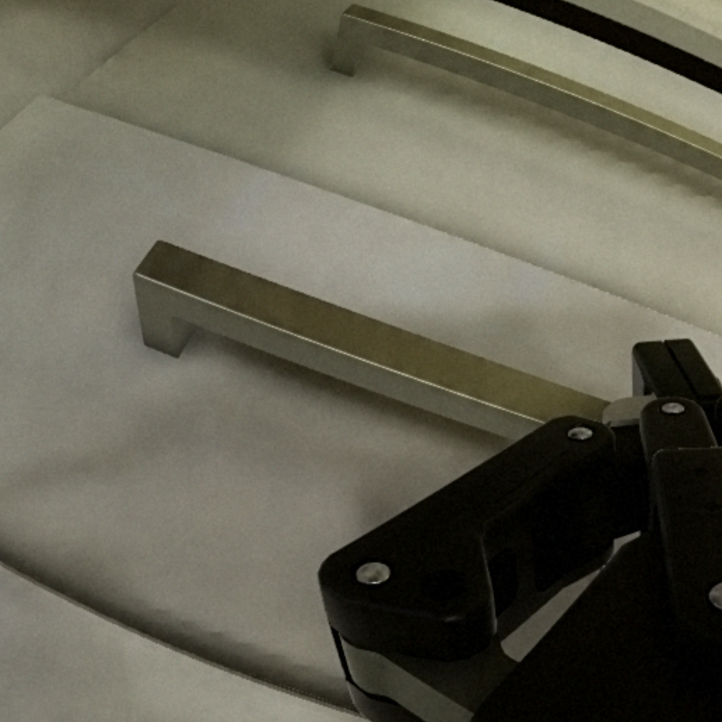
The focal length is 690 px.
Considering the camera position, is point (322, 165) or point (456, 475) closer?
point (456, 475)

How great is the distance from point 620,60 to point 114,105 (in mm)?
285

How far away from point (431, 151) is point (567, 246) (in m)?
0.070

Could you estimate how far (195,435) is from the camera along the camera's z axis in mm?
177

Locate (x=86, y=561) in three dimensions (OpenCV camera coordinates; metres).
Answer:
(-0.067, 0.048, 0.153)

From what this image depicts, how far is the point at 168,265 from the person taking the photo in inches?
6.60

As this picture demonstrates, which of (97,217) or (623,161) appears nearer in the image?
(97,217)

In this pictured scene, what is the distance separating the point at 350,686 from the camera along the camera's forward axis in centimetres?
9.4

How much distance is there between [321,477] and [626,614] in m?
0.109

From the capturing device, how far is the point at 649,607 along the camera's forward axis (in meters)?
0.074

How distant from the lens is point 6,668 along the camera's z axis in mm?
122

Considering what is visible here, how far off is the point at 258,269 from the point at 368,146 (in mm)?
90

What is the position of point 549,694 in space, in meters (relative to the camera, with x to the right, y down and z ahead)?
(0.019, 0.036, 0.066)

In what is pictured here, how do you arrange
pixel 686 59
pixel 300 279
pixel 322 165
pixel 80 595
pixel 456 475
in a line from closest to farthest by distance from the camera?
1. pixel 80 595
2. pixel 456 475
3. pixel 300 279
4. pixel 322 165
5. pixel 686 59

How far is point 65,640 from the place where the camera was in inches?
5.05

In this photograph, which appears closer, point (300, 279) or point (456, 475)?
point (456, 475)

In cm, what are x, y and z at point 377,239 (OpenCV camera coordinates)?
(0.5, -4.0, 22.6)

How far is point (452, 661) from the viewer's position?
0.080 meters

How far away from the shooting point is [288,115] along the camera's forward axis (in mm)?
275

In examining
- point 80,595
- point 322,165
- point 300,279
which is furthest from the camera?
point 322,165

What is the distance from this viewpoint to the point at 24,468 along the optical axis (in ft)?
0.536

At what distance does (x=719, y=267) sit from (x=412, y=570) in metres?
0.240

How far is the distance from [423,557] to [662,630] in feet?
0.107
